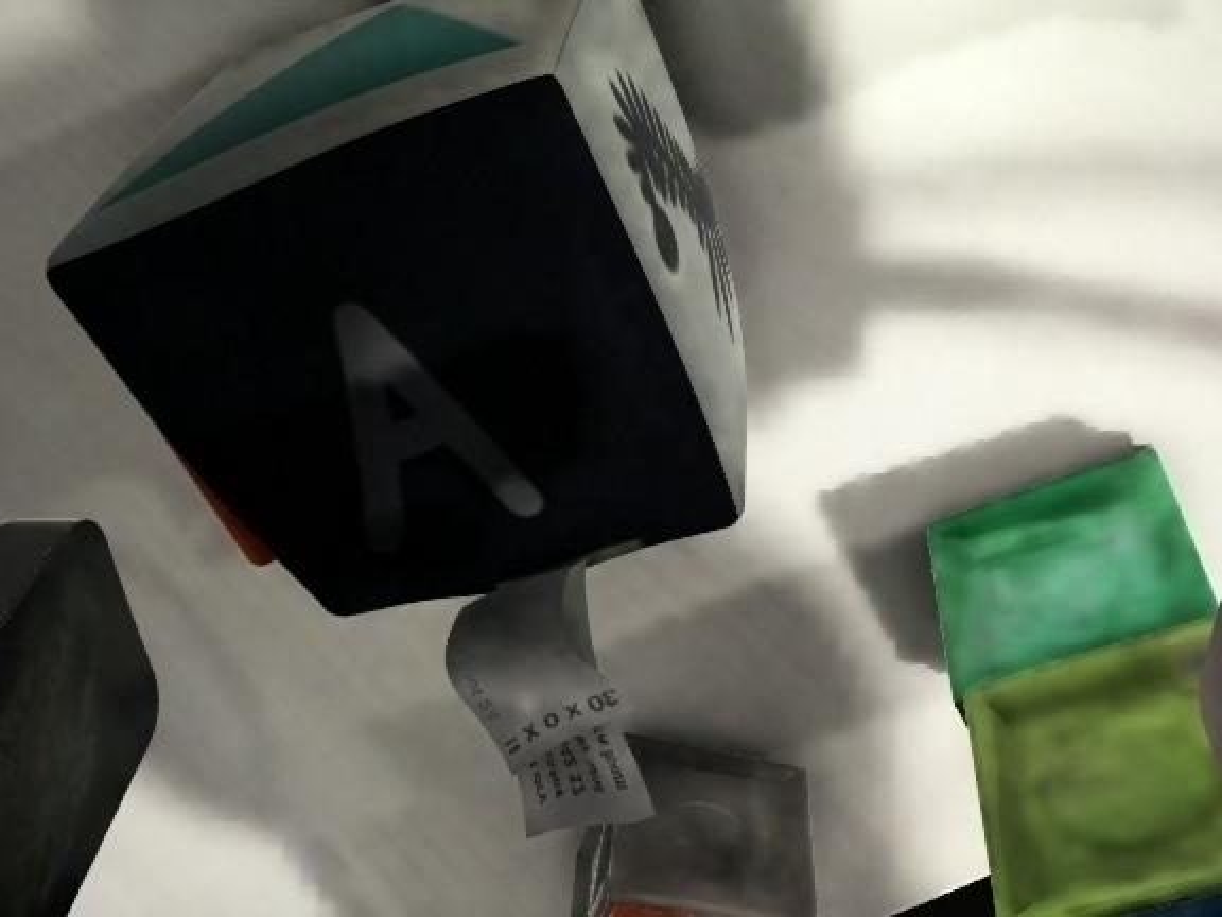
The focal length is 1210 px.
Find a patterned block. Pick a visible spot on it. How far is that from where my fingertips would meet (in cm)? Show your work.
Where the fingertips would meet: at (679, 514), depth ≈ 10.6 cm
Patterned block: at (344, 262), depth ≈ 15.8 cm
Ahead = object depth − fingertip depth = 15.8 − 10.6 = 5.2 cm
Right of the fingertips ≈ -4.5 cm
Down from the fingertips ≈ -3.1 cm
Straight-line distance = √(ahead² + right² + down²) = √(5.2² + (-4.5)² + (-3.1)²) = 7.5 cm
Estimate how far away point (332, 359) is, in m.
0.17
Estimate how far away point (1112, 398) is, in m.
0.26
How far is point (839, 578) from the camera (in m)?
0.29
